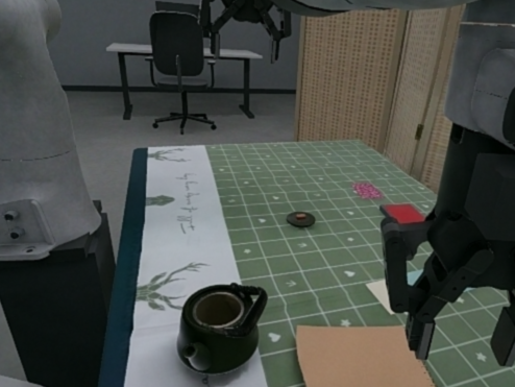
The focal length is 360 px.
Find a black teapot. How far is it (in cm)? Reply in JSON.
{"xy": [206, 327], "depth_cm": 37.0}
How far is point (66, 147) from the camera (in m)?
0.547
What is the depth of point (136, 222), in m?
0.673
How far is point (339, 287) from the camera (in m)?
0.548
